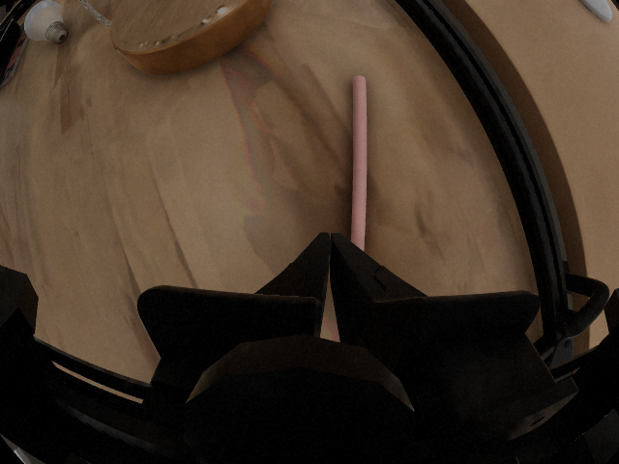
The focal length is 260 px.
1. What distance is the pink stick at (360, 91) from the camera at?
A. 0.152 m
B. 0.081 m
A
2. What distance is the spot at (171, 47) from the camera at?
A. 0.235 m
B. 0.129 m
B
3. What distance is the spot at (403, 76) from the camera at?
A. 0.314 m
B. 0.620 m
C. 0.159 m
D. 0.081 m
C
